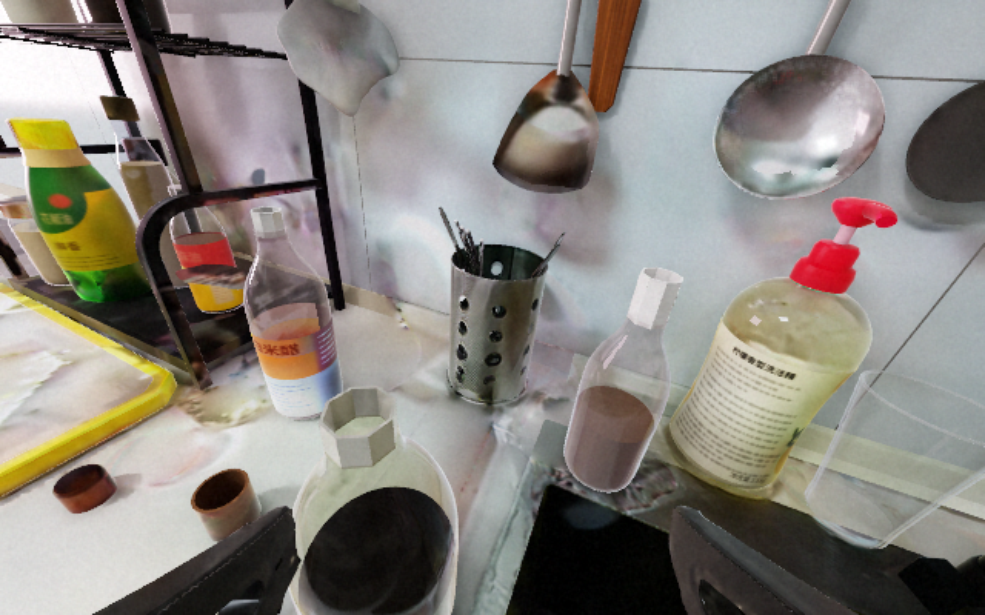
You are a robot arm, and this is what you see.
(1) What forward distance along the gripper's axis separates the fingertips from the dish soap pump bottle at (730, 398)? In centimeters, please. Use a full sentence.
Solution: Depth-wise, along the approach, the dish soap pump bottle at (730, 398) lies in front of the fingers by 20.1cm.
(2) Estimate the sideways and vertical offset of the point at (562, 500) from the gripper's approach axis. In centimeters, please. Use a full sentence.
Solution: To line the gripper up with the point at (562, 500) in its own frame, it should move 6.7cm right and 18.0cm down.
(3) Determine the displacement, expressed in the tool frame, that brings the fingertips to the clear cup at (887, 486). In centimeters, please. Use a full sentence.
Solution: The fingertips will meet the clear cup at (887, 486) after a gripper-frame move of 29.7cm right, 12.1cm down and 14.8cm forward.
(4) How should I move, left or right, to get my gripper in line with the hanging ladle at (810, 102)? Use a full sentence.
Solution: Horizontally, the hanging ladle at (810, 102) is offset from the gripper to the right.
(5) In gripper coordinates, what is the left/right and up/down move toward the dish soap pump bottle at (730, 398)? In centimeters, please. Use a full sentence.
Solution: The in-plane displacement from the gripper axis to the dish soap pump bottle at (730, 398) amounts to 20.8cm right and 7.9cm down.
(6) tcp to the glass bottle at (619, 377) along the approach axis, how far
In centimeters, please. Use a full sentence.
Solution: Only counting the approach direction, the glass bottle at (619, 377) is forward of the fingertip plane by 16.7cm.
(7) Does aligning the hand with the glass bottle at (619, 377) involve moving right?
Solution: Yep
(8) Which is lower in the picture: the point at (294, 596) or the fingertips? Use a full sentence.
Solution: The point at (294, 596) is lower in the picture.
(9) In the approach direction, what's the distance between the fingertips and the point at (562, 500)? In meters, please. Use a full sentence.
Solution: Along the tool axis, the point at (562, 500) sits beyond the tool tip by 0.195m.
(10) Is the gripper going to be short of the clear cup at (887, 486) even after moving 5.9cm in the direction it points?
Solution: Yep
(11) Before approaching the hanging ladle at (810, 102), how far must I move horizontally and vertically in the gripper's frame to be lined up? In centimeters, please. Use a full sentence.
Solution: To center the hanging ladle at (810, 102) on the tool axis, the gripper moves 24.6cm right and 15.9cm up.
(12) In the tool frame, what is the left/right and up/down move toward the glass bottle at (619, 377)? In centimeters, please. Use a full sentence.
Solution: Aligning the claw with the glass bottle at (619, 377) in gripper coordinates takes 9.6cm right and 4.1cm down.
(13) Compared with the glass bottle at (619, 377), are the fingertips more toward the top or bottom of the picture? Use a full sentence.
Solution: The fingertips are closer to the bottom edge than the glass bottle at (619, 377).
